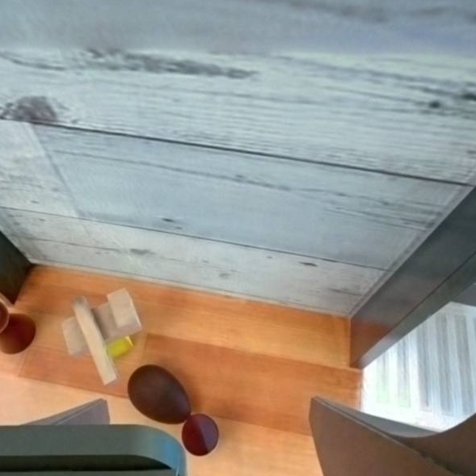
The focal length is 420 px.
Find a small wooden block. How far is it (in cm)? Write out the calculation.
Position in the image: (117, 326)
Edges: (106, 294), (124, 336)
Span in the image = sqrt((124 - 106)^2 + (336 - 294)^2) = 46 px
True span: about 3.8 cm
Depth = focal length * true span / span in the image = 420 * 3.8 / 46 = 34.7 cm
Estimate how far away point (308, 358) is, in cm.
39.0
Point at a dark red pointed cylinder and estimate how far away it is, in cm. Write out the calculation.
Position in the image: (200, 439)
Edges: (181, 434), (218, 434)
Span in the image = 218 - 181 = 37 px
True span: about 2.7 cm
Depth = focal length * true span / span in the image = 420 * 2.7 / 37 = 30.6 cm
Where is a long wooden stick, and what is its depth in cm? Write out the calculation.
Position in the image: (88, 322)
Edges: (76, 298), (113, 384)
Span in the image = sqrt((113 - 76)^2 + (384 - 298)^2) = 94 px
True span: about 7.2 cm
Depth = focal length * true span / span in the image = 420 * 7.2 / 94 = 32.2 cm
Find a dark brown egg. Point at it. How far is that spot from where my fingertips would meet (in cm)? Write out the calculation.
Where the fingertips would meet: pixel (209, 407), depth: about 15.3 cm
Dark brown egg: pixel (171, 405), depth: about 34.1 cm
Forward = object depth - fingertip depth = 34.1 - 15.3 = 18.8 cm
Right of the fingertips: about -3.2 cm
Down from the fingertips: about 8.2 cm
Distance = sqrt(forward^2 + right^2 + down^2) = sqrt(18.8^2 + (-3.2)^2 + 8.2^2) = 20.8 cm
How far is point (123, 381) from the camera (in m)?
0.383
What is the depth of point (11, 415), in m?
0.370
